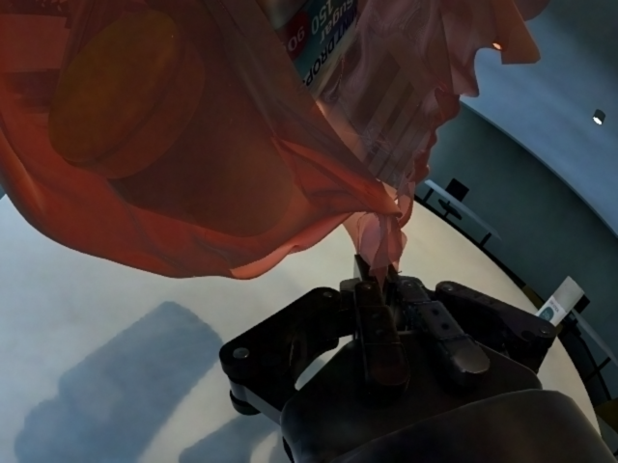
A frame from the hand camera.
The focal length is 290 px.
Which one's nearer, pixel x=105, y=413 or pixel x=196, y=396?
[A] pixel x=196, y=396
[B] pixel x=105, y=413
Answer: B
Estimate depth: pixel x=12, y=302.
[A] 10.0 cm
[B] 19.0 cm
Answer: A
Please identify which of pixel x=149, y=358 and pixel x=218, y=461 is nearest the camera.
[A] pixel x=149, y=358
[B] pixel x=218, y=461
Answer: B
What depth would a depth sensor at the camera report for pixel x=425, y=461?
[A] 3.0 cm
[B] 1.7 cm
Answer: A
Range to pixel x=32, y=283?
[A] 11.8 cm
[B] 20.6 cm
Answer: A
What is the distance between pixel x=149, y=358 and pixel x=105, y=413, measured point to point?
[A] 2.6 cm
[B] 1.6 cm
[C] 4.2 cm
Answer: C
